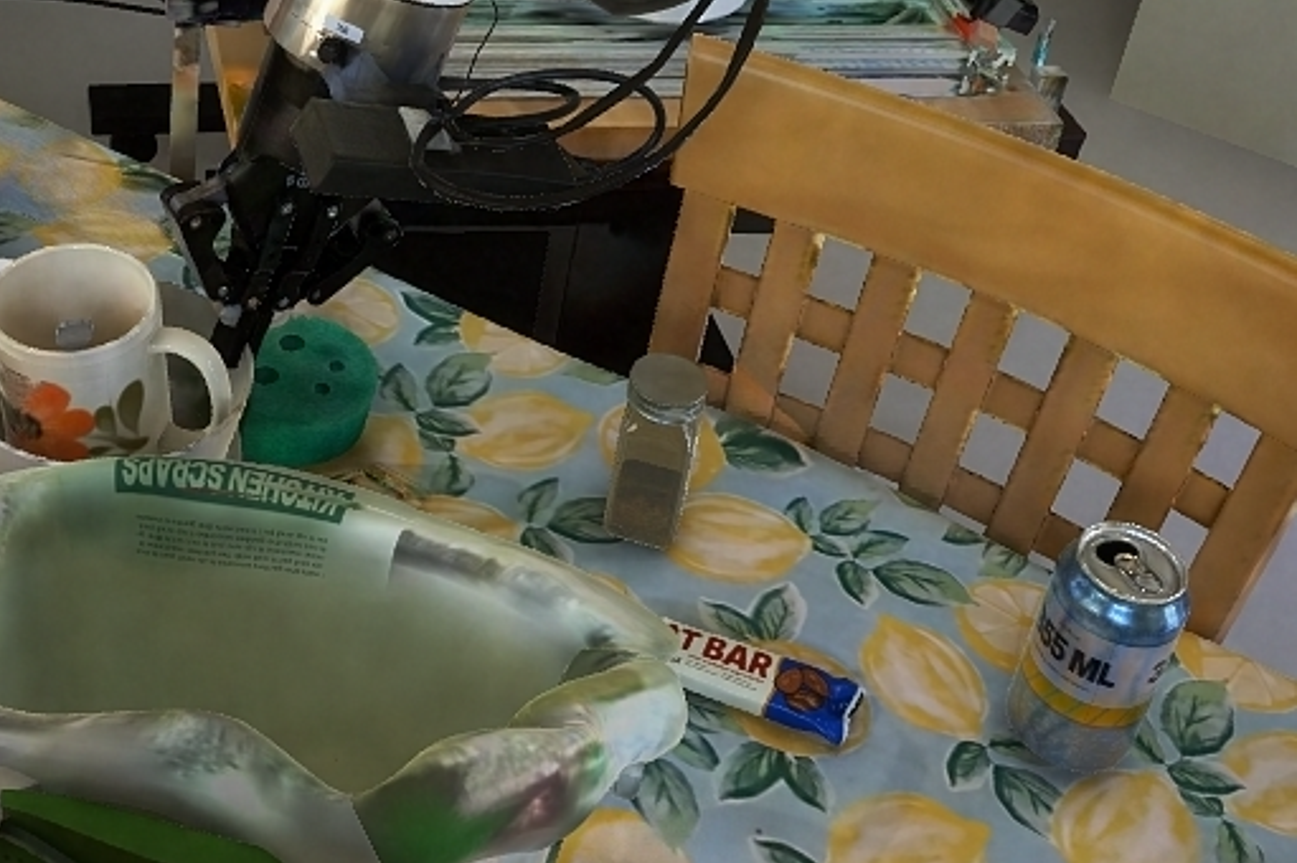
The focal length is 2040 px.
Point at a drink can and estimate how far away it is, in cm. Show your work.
Location: (1087, 678)
Edges: (1048, 761), (1147, 530)
Span in the image = sqrt((1147 - 1048)**2 + (761 - 530)**2) = 251 px
Physical span ~ 12.8 cm
Distance from the camera = focal length * physical span / span in the image = 2040 * 12.8 / 251 = 104.0 cm
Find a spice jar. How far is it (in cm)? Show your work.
Location: (651, 496)
Edges: (612, 467), (687, 482)
Span in the image = sqrt((687 - 612)**2 + (482 - 467)**2) = 76 px
Physical span ~ 4.1 cm
Distance from the camera = focal length * physical span / span in the image = 2040 * 4.1 / 76 = 110.1 cm
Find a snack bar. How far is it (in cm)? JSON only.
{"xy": [770, 684], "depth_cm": 103.9}
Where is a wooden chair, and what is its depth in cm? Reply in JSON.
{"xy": [983, 211], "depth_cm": 116.7}
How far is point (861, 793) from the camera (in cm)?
100.8
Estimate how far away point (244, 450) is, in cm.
115.1
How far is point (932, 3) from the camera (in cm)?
153.5
